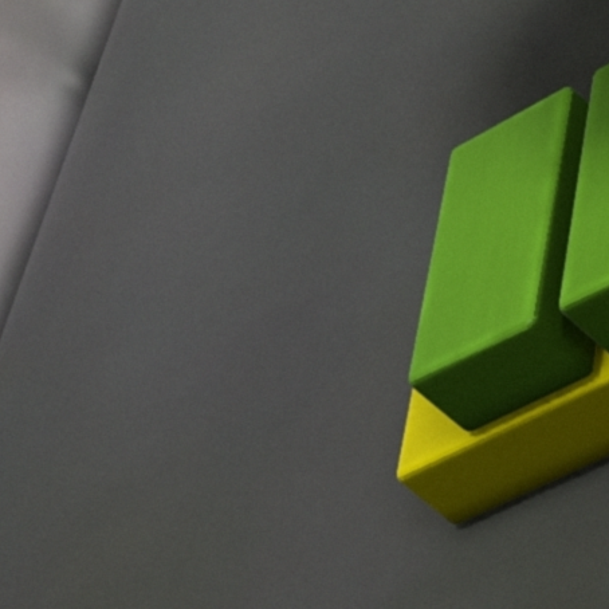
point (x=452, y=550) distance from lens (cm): 51.5
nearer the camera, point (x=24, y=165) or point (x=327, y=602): point (x=327, y=602)
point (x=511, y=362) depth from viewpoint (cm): 48.5
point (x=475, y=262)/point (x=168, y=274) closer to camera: point (x=475, y=262)
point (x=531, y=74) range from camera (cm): 59.3
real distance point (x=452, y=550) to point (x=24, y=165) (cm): 24.3
